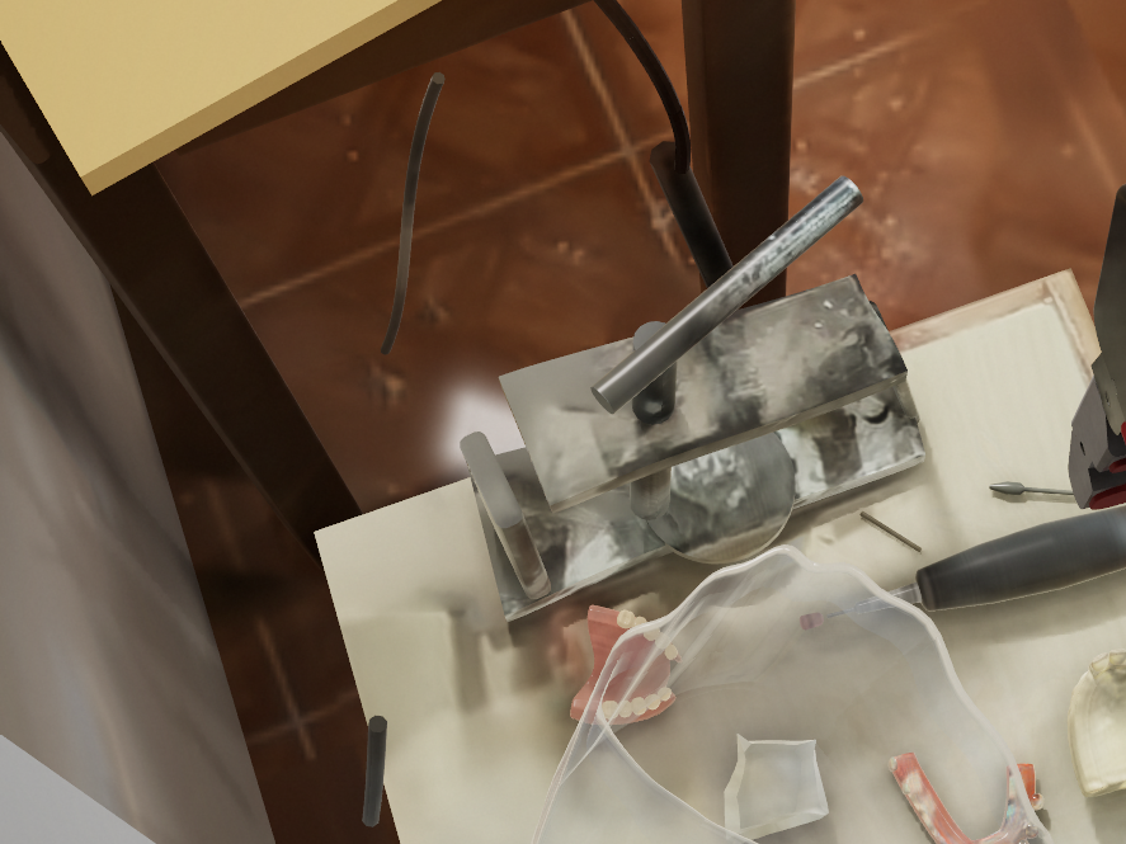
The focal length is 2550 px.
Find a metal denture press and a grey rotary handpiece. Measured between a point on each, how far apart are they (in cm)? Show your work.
Metal denture press: at (721, 387), depth ≈ 105.6 cm
Grey rotary handpiece: at (1080, 555), depth ≈ 113.2 cm
Gap across the image ≈ 17.6 cm
Depth gap = 113.2 − 105.6 = 7.6 cm
Straight-line distance = √(gap across the image² + depth gap²) = √(17.6² + 7.6²) = 19.2 cm
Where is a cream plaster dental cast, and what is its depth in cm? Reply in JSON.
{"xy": [1117, 729], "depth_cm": 112.0}
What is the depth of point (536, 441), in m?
1.05
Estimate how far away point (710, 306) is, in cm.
100.3
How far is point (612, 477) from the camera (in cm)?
104.4
